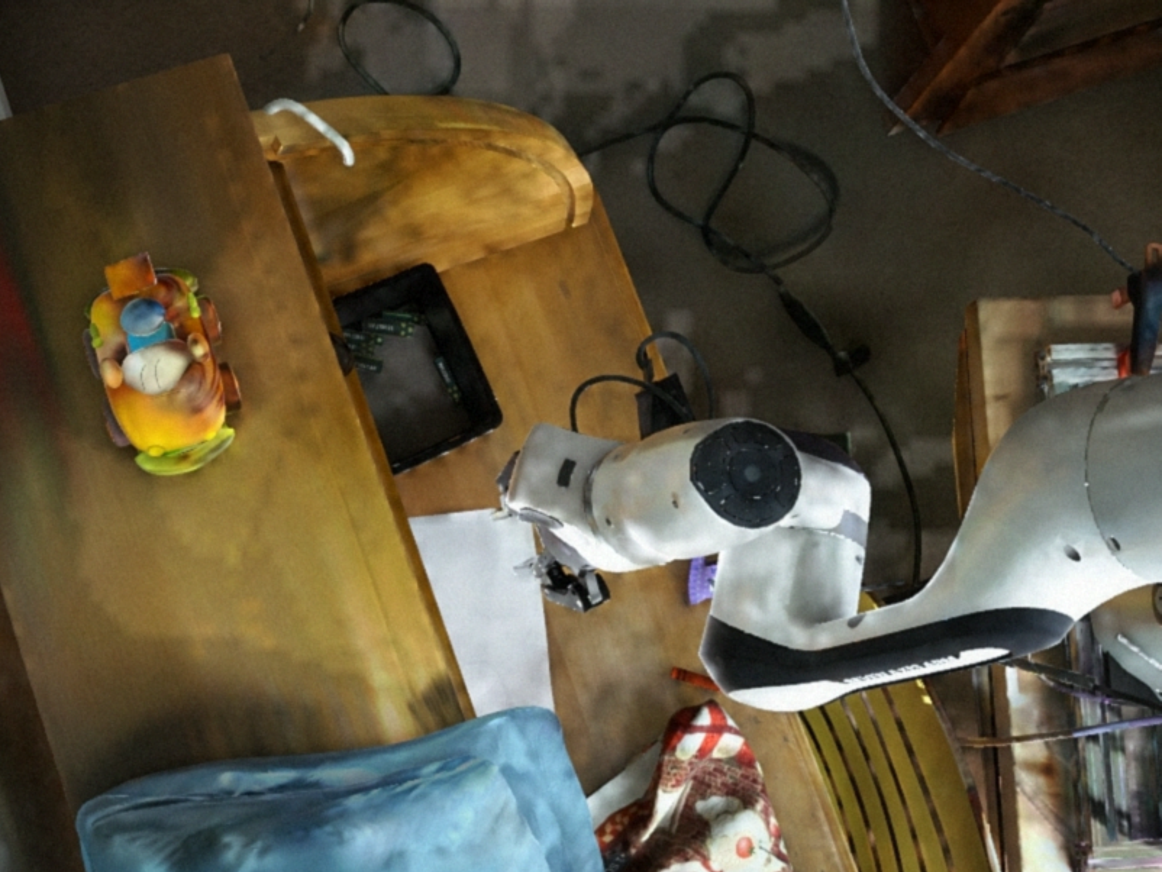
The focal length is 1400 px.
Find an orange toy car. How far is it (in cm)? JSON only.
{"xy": [158, 329], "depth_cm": 85.9}
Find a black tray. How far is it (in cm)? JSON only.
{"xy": [423, 422], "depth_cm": 131.6}
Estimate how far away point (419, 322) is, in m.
1.321
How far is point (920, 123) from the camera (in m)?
2.194
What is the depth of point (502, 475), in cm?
113.1
